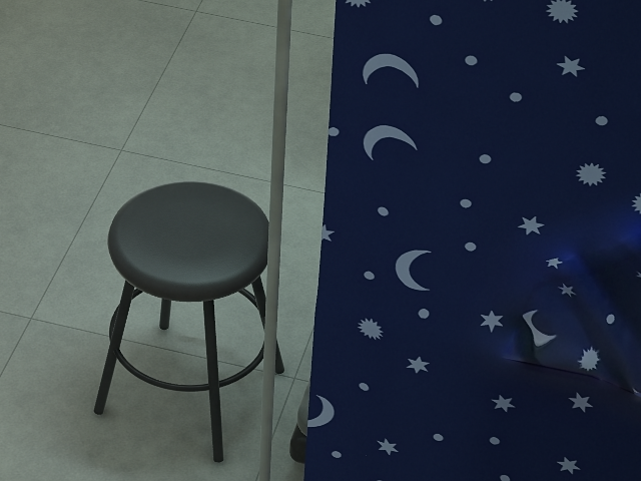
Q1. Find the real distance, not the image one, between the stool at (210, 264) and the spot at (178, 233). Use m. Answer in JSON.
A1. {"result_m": 0.10}

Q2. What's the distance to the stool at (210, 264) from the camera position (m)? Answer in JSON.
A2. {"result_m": 3.61}

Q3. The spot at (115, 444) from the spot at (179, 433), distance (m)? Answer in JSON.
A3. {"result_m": 0.13}

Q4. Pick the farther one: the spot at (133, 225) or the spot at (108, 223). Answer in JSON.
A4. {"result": "spot at (108, 223)"}

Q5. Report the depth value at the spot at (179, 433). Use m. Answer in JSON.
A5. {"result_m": 3.90}

